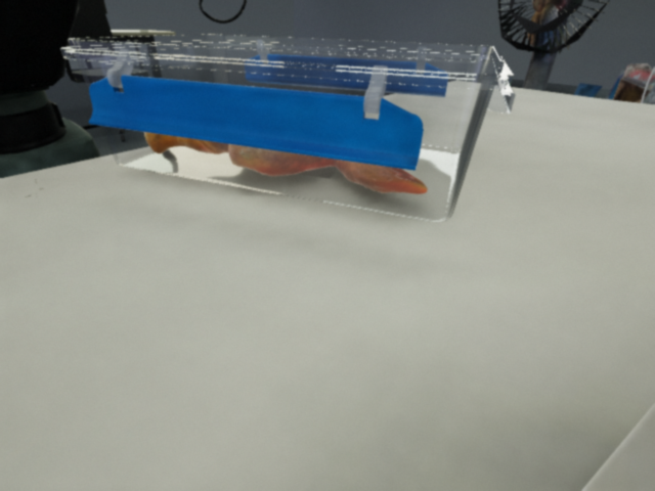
[request] Not the pixel distance, the real one: how far is the spot at pixel (x=410, y=299) from the clear food container near (x=276, y=121) (centimetres)? Just the number.
[reply] 8.3
[request] Not the pixel distance, the real one: how far is the spot at pixel (x=32, y=295) from the spot at pixel (x=126, y=106) (centimetres)? Just the number.
[reply] 9.2
[request] Not the pixel distance, the real one: how far is the spot at pixel (x=224, y=474) from the spot at pixel (x=295, y=132) (centimetres)? Just the number.
[reply] 11.2
[request] Not the pixel distance, the real one: how far is the spot at pixel (x=7, y=102) from the spot at pixel (x=154, y=439) (centimetres)? Just the number.
[reply] 37.6
[request] How far off is the spot at pixel (x=7, y=102) from whoever took this picture (centimetres)? Just the number.
[reply] 31.1
[request] Compare the depth of the spot at pixel (x=295, y=132) and the spot at pixel (x=154, y=439); which is closer to the camera?
[reply] spot at pixel (x=154, y=439)
